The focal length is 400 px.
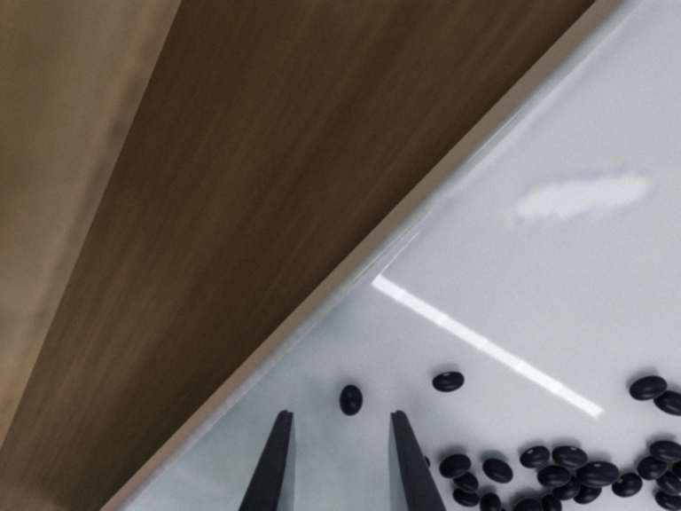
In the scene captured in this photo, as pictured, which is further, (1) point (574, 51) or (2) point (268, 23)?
(2) point (268, 23)

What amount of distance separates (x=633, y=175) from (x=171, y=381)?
120 mm

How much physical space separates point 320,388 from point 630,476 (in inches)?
3.54

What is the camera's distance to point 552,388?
102 mm

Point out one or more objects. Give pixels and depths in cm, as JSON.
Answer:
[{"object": "black bean", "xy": [626, 485], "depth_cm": 10.9}]

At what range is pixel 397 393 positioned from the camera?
0.341ft

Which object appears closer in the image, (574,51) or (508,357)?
(574,51)

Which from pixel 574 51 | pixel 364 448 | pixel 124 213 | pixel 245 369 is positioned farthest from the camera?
pixel 364 448

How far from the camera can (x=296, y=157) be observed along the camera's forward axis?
8.3 cm

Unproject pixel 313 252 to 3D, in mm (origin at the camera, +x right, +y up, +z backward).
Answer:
(-6, 1, -91)

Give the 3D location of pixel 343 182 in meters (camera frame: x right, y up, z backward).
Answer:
(0.001, 0.016, -0.085)

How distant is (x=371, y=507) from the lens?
4.81 inches

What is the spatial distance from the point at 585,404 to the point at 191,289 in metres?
0.105

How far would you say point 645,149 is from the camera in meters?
0.078

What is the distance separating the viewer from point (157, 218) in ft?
0.293

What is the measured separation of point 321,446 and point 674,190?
105 mm

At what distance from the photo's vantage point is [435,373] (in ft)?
0.331

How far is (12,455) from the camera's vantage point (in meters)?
0.122
